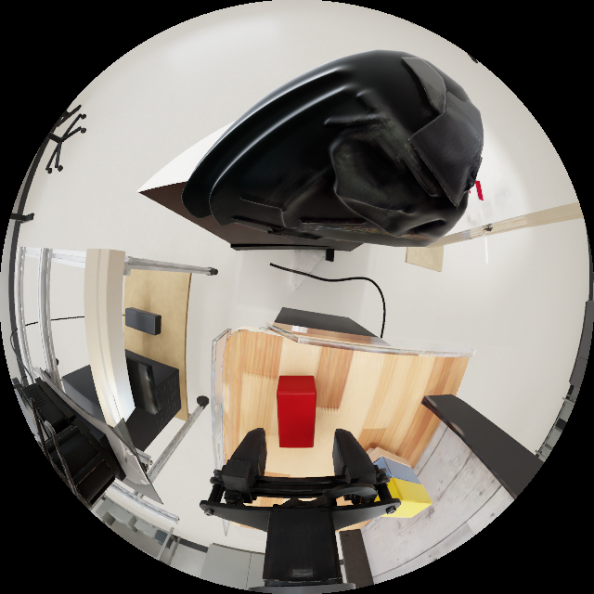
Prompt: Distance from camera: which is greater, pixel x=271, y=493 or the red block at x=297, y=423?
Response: The red block at x=297, y=423

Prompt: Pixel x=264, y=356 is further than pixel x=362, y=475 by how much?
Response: About 9 cm

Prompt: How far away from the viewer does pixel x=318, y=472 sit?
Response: About 18 cm

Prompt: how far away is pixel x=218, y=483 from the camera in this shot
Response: About 7 cm

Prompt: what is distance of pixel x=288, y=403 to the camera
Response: About 14 cm

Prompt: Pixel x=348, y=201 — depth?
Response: About 17 cm

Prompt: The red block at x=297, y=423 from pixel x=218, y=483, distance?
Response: About 8 cm

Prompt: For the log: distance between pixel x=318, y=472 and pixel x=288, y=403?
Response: About 14 cm

